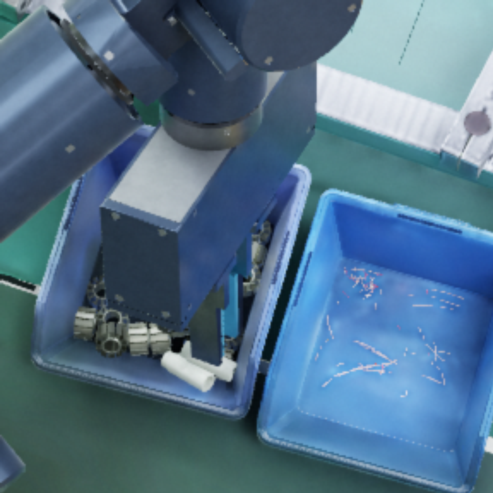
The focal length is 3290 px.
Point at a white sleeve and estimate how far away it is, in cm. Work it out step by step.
Pixel: (194, 377)
Opposite edges: (162, 357), (211, 385)
Apparent size = √((211 - 162)² + (385 - 357)²) = 56 px
Physical size ≈ 3.1 cm
Distance = focal length × physical size / apparent size = 3290 × 3.1 / 56 = 182.1 cm
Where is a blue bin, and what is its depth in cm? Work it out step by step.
Pixel: (444, 459)
Opposite edges: (362, 472), (433, 214)
Apparent size = √((433 - 362)² + (472 - 214)²) = 268 px
Physical size ≈ 14.5 cm
Distance = focal length × physical size / apparent size = 3290 × 14.5 / 268 = 178.0 cm
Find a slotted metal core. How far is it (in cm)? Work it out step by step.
Pixel: (105, 339)
Opposite edges: (112, 321), (112, 357)
Apparent size = 357 - 321 = 36 px
Physical size ≈ 2.0 cm
Distance = focal length × physical size / apparent size = 3290 × 2.0 / 36 = 182.8 cm
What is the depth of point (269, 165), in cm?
168.9
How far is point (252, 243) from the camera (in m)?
1.815
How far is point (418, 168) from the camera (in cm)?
185.1
